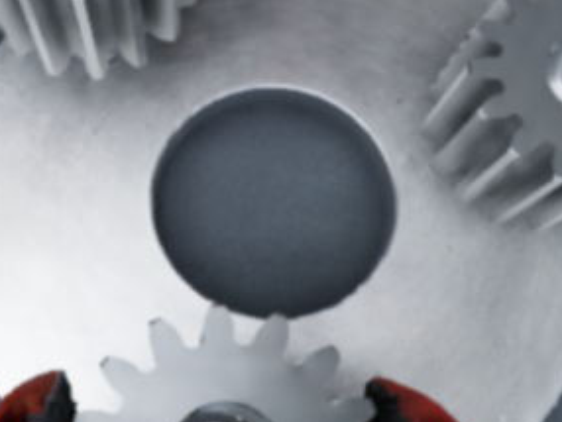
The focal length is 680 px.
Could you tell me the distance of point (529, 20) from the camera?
0.442 ft

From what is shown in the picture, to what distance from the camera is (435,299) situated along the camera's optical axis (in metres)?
0.142

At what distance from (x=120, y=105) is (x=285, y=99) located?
0.037 m

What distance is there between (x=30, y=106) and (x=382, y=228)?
0.080m

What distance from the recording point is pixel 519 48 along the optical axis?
13.3 cm

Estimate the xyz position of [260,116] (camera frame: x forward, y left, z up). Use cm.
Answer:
(15.9, 0.5, 2.1)

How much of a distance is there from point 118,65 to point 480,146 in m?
0.076

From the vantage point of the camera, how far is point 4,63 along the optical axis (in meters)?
0.146

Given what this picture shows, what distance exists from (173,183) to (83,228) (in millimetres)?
24

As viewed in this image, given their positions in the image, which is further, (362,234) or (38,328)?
(362,234)

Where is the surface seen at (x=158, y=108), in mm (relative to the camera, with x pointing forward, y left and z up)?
(147, 27, 22)

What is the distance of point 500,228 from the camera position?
149 mm

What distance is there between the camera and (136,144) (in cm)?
14.4

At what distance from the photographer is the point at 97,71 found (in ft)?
0.418

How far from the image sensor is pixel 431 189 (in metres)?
0.150

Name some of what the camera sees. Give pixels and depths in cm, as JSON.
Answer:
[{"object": "silver planetary gear", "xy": [268, 385], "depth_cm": 8.9}]
